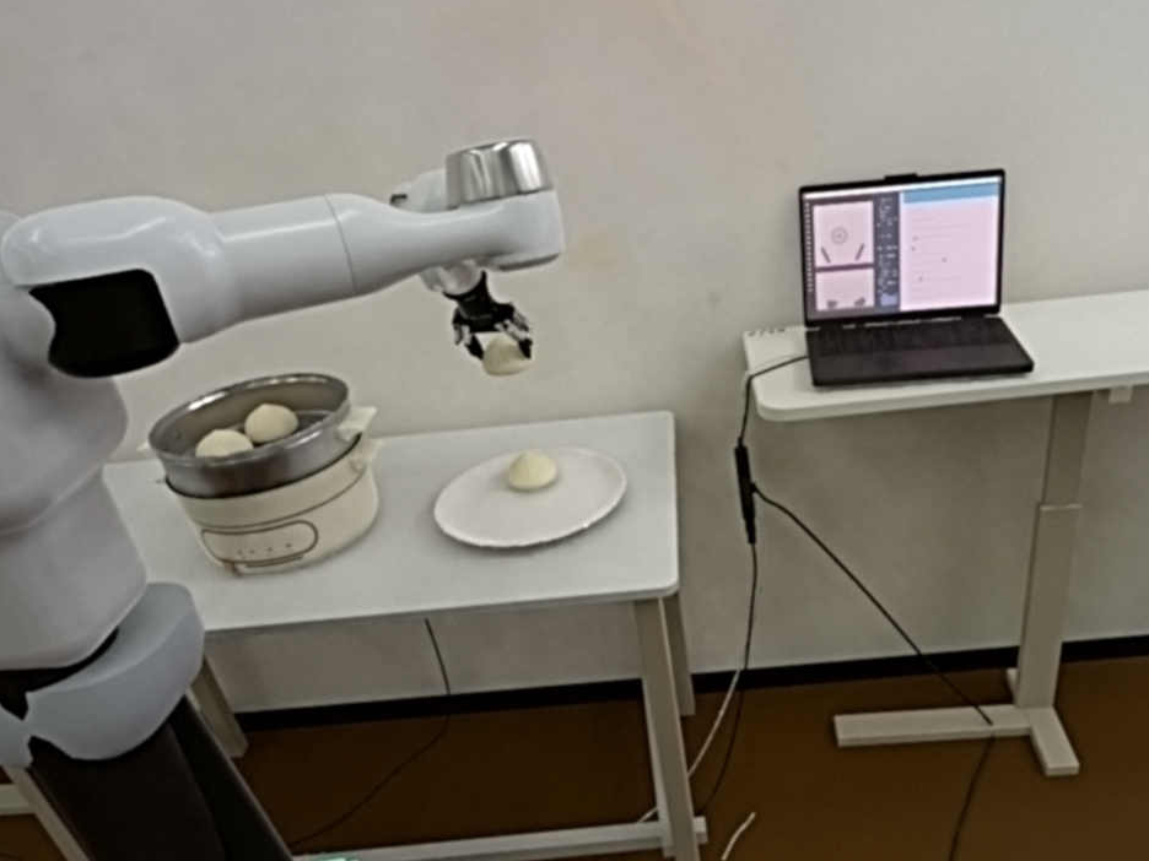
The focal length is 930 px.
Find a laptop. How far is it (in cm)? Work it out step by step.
Location: (931, 239)
Opposite edges: (802, 284), (1002, 270)
Span in the image = √((1002 - 802)² + (284 - 270)²) = 200 px
True span ≈ 34.5 cm
Depth = focal length × true span / span in the image = 930 × 34.5 / 200 = 160.4 cm
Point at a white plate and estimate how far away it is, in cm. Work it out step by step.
Location: (568, 510)
Opposite edges: (434, 515), (624, 477)
Span in the image = √((624 - 434)² + (515 - 477)²) = 194 px
True span ≈ 31.6 cm
Depth = focal length × true span / span in the image = 930 × 31.6 / 194 = 151.5 cm
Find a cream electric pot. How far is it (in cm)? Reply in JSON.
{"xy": [291, 546], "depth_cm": 144.1}
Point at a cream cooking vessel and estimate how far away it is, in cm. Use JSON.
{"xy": [321, 492], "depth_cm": 143.1}
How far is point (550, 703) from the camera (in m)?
2.233
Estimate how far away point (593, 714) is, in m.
2.200
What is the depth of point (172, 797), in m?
1.013
